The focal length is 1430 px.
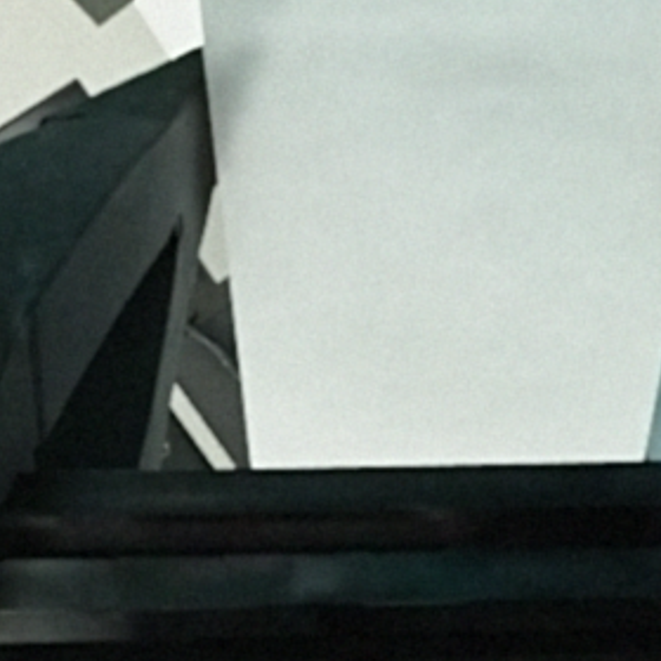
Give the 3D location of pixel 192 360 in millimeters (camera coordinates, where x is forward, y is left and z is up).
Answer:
(662, 63, -13)

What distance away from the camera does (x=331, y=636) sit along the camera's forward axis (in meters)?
0.092

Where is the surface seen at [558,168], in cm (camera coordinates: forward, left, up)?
(15.2, -2.4, 1.7)

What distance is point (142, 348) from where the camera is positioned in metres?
0.137

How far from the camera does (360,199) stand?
15.5cm

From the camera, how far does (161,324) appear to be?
0.138m

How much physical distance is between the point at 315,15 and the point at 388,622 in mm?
69

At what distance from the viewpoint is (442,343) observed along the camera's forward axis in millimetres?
174

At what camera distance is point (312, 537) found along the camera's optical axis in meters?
0.092

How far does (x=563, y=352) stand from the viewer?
175 mm

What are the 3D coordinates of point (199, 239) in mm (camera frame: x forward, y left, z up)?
(155, 14, 10)

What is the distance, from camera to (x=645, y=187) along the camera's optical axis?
0.503 ft

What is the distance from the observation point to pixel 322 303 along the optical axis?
0.168 meters
